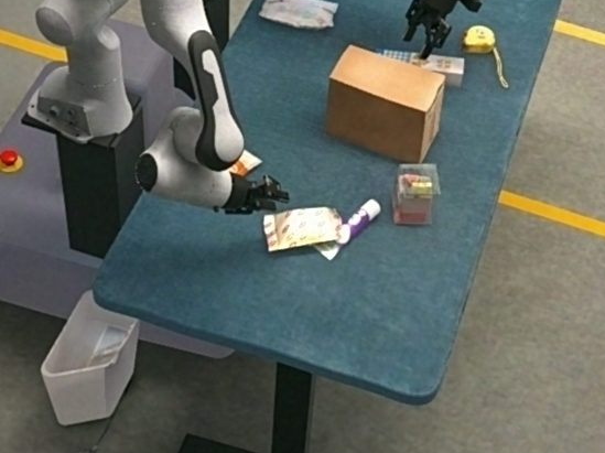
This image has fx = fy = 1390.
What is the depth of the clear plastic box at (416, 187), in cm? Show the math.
True size ≈ 12.6 cm
Edge pixels: (416, 164), (416, 223)
Apparent size = 223 - 164 = 59 px
Distance from the camera = focal length × true size / apparent size = 1390 × 12.6 / 59 = 296.8 cm
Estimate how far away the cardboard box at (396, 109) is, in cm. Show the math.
True size ≈ 25.8 cm
Edge pixels: (328, 88), (438, 122)
Apparent size = √((438 - 328)² + (122 - 88)²) = 115 px
Distance from the camera = focal length × true size / apparent size = 1390 × 25.8 / 115 = 311.8 cm
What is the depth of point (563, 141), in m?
4.23
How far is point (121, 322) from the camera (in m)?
3.39
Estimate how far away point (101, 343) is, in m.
3.38
